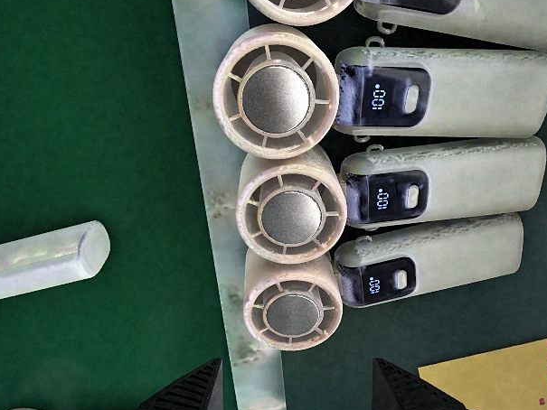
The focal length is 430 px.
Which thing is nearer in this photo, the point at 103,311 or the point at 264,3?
the point at 264,3

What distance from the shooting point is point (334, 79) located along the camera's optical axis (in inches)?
7.19

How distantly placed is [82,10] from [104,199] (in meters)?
0.111

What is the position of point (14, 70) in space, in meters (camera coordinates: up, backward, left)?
(0.076, -0.246, 0.146)

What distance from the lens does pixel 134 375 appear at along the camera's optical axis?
34.9 centimetres

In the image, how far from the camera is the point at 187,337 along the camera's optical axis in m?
0.331

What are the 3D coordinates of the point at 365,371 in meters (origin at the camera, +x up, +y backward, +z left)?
(-0.128, -0.331, -0.071)

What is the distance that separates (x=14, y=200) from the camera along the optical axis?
0.924 feet

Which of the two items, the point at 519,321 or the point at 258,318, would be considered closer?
the point at 258,318

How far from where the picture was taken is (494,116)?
0.702 feet

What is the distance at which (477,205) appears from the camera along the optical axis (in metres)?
0.234

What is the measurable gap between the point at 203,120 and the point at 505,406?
1.055 ft

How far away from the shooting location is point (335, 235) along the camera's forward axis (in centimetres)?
21.6

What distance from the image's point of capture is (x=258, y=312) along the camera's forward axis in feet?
0.838

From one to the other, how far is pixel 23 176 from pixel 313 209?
0.189 m

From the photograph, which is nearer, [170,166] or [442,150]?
[442,150]

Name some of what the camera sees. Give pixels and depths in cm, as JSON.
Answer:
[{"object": "white fan", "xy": [78, 251], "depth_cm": 25.0}]

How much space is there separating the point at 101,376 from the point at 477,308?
0.292 meters
